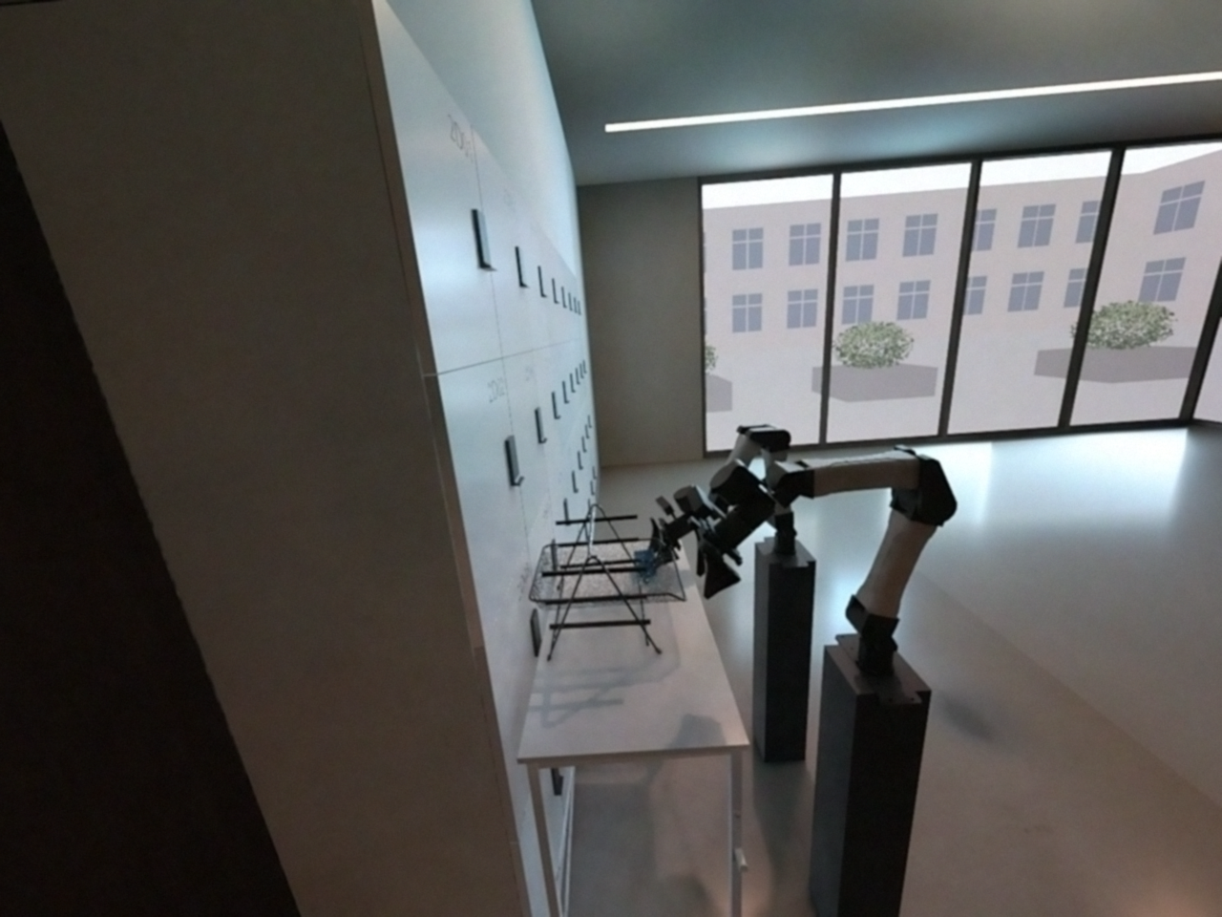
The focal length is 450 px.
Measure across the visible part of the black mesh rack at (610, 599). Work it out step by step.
True size ≈ 35.5 cm
Edge pixels: (531, 585), (680, 576)
Size in pixels = √((680 − 531)² + (585 − 576)²) = 149 px
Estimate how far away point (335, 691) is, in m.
0.760
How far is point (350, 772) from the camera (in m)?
0.808
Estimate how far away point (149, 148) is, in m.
0.545
